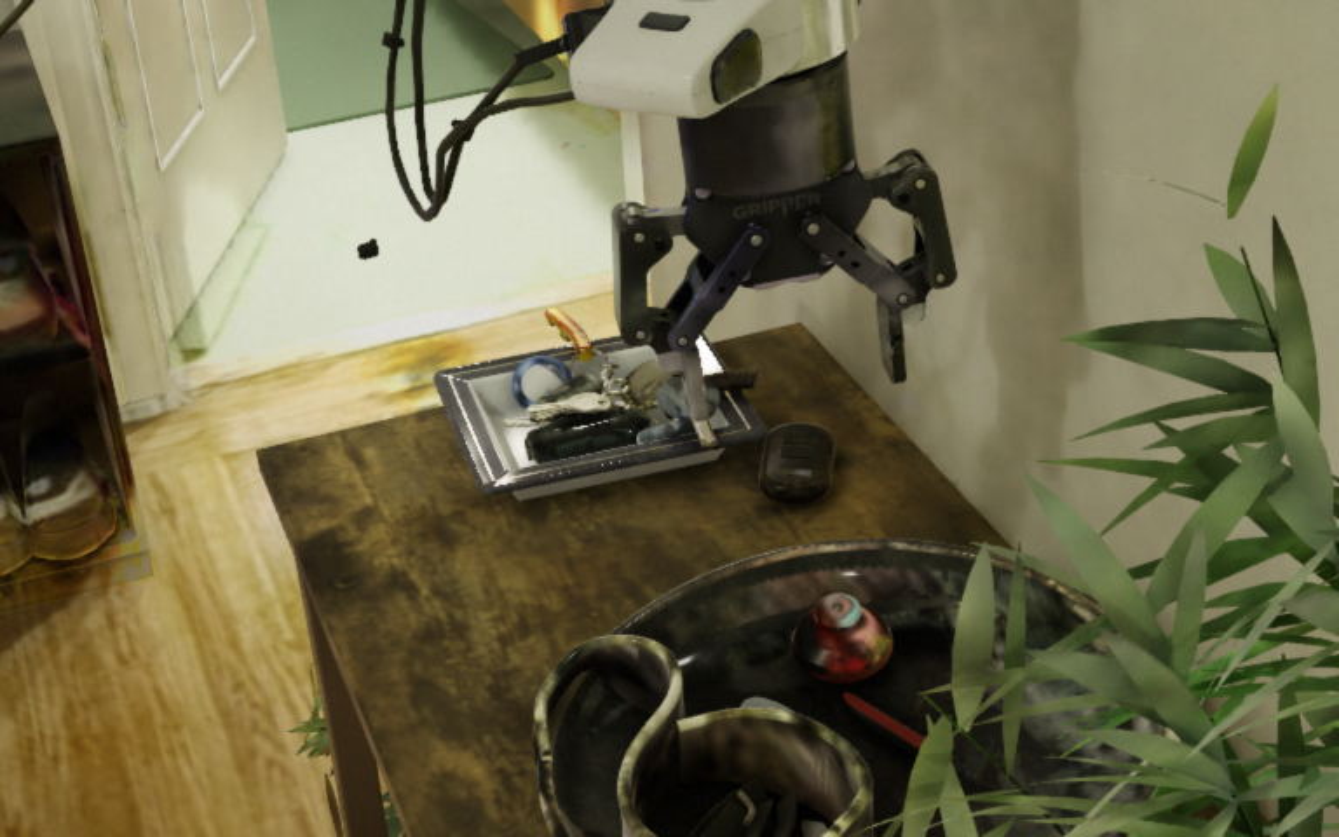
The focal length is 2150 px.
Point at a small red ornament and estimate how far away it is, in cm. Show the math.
Pixel: (862, 651)
Opposite edges: (800, 620), (885, 662)
Span in the image = sqrt((885 - 800)**2 + (662 - 620)**2) = 95 px
True span ~ 4.6 cm
Distance = focal length * true span / span in the image = 2150 * 4.6 / 95 = 104.1 cm
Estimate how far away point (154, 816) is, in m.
2.135
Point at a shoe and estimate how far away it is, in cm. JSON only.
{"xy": [56, 442], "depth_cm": 249.9}
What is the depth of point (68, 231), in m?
2.255
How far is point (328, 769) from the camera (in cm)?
218.2
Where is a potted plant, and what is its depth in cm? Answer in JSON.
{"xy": [1299, 515], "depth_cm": 39.3}
